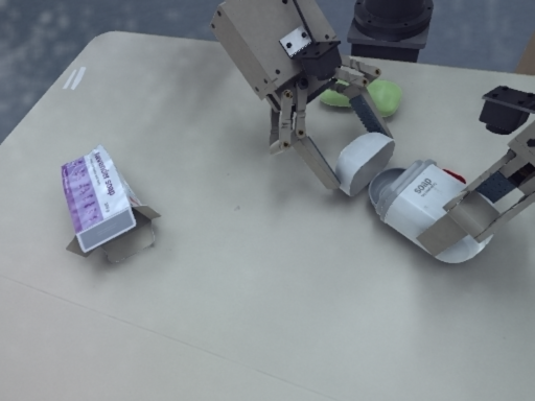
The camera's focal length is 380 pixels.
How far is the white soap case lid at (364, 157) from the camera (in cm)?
35.7
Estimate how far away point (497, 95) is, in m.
0.248
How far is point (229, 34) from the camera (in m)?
0.323
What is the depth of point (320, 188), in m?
0.386
